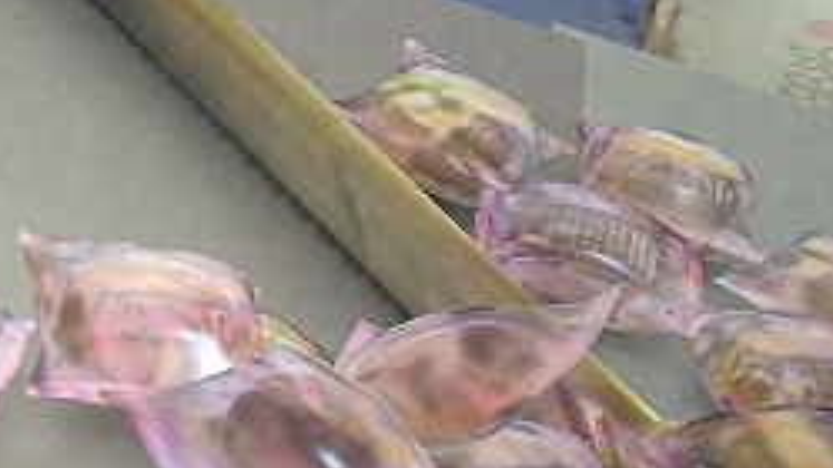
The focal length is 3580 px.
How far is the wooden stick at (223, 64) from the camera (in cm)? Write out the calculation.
Real size ≈ 3.1 cm
Edge pixels: (194, 95), (254, 33)
Size in the image = sqrt((254 - 194)^2 + (95 - 33)^2) = 86 px
Distance from the camera = focal length * real size / size in the image = 3580 * 3.1 / 86 = 129.0 cm
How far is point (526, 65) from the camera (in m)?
1.426
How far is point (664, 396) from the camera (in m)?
1.207
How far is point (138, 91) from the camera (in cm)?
130.0
